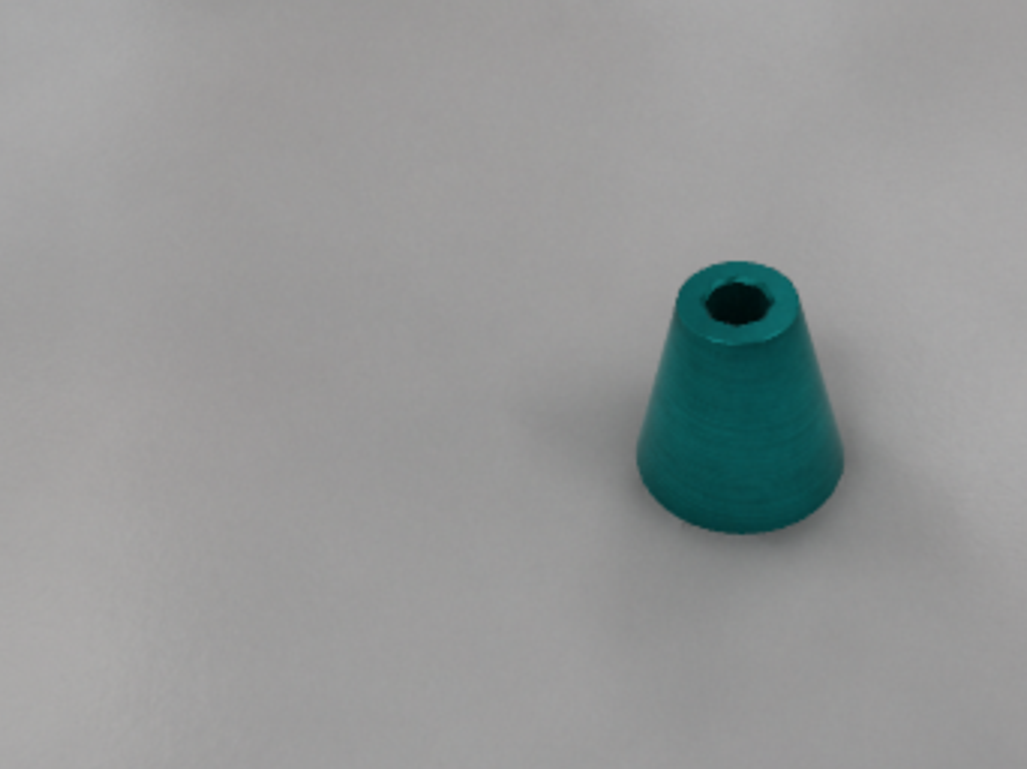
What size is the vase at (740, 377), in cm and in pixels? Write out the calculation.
Actual span ≈ 6.2 cm
Opposite edges: (740, 262), (740, 533)
Span in pixels = 533 - 262 = 271 px
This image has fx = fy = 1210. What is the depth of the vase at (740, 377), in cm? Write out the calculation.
Distance = focal length * actual span / span in pixels = 1210 * 6.2 / 271 = 27.7 cm
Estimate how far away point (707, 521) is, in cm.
27.5
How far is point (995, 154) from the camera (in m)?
0.37
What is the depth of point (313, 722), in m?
0.25
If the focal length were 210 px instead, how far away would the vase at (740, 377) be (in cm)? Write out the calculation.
Distance = focal length * actual span / span in pixels = 210 * 6.2 / 271 = 4.8 cm
